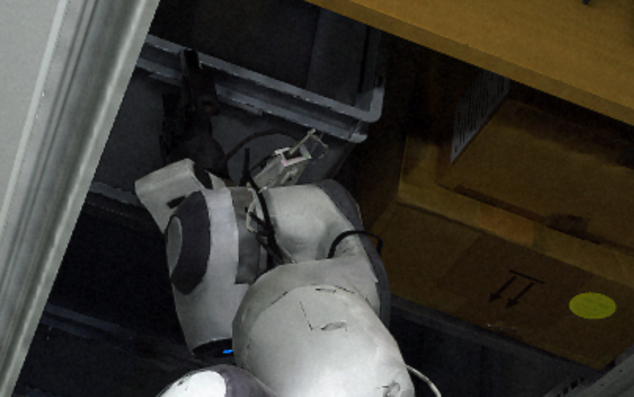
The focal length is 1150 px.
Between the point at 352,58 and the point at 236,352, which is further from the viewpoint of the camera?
the point at 352,58

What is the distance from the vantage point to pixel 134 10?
0.498 metres

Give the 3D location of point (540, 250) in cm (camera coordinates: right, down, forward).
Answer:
(28.7, 6.6, 148.8)

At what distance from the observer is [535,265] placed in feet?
4.959

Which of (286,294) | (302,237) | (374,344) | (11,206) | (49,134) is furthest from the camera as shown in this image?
(302,237)

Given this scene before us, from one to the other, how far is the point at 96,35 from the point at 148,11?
0.043 meters

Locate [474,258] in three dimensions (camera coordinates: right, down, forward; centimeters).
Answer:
(20.7, 7.8, 152.1)

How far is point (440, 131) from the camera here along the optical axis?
1540 mm

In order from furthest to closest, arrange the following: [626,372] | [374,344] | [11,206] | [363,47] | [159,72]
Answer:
[626,372]
[363,47]
[159,72]
[374,344]
[11,206]

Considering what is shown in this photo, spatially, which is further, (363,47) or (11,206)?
(363,47)

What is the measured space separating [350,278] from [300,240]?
177 millimetres

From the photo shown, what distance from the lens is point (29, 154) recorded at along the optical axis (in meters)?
0.587

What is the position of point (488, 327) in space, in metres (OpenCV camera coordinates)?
(0.243, 0.182, 1.642)

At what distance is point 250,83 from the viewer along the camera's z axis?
1326 mm

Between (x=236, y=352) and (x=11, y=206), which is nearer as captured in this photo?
(x=11, y=206)

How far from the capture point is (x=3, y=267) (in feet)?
2.247

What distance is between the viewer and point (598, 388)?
171.6 centimetres

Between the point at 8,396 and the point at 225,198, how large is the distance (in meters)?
0.313

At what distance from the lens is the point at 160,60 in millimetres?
1314

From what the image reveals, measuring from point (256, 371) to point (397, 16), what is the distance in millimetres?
499

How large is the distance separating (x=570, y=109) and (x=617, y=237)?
233 millimetres

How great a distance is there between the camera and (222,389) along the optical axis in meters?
0.692

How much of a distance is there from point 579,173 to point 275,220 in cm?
51.4
